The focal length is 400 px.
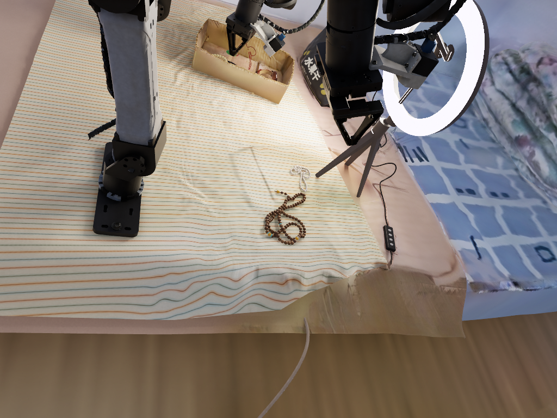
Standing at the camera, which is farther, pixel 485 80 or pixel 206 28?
pixel 485 80

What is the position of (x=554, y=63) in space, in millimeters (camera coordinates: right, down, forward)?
(957, -503, 1396)

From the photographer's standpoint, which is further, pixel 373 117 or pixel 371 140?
pixel 371 140

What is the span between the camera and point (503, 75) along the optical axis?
4.905 ft

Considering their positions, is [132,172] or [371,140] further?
[371,140]

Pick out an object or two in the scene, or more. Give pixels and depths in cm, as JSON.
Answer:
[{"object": "black inline switch", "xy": [389, 246], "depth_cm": 89.1}, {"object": "brown bead necklace", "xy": [269, 220], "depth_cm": 79.2}, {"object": "ring light", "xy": [466, 91], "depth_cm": 65.1}]

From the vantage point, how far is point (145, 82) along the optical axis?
0.522m

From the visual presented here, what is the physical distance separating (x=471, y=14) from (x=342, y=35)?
316mm

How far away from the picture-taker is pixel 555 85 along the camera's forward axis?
1.369 meters

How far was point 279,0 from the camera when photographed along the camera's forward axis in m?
0.962

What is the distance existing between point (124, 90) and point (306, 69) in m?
0.763

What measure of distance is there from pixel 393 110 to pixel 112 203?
1.856 ft

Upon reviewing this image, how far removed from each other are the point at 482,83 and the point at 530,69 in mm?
162

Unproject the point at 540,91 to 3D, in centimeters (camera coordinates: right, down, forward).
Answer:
(90.6, -40.5, 138.8)

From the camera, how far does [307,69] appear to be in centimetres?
118.9

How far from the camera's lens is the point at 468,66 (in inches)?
25.34

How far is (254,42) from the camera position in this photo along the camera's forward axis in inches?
43.71

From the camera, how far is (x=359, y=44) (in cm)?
46.1
